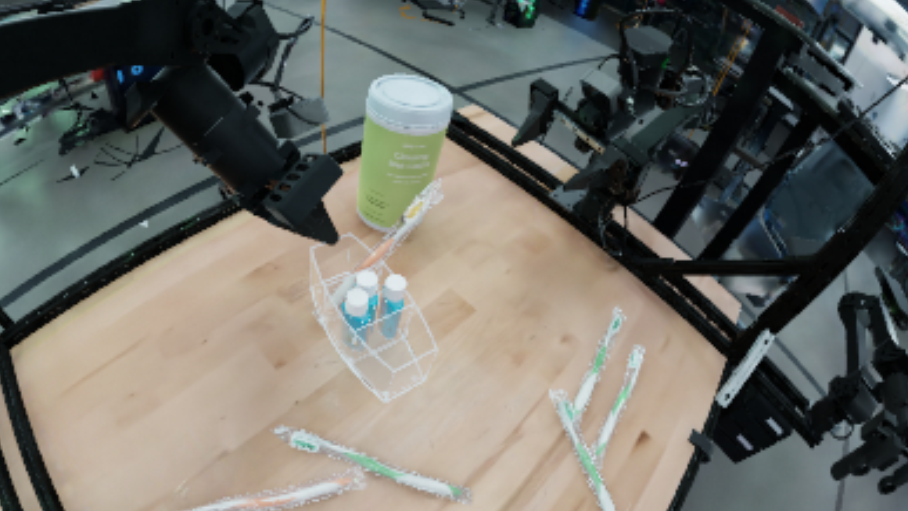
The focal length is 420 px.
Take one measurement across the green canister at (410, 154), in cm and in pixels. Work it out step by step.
Actual size ≈ 10.0 cm
Opposite edges: (361, 149), (438, 157)
Size in pixels = √((438 − 361)² + (157 − 149)²) = 77 px
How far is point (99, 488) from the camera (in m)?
0.326
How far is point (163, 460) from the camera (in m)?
0.365
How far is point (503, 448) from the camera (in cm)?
44.0
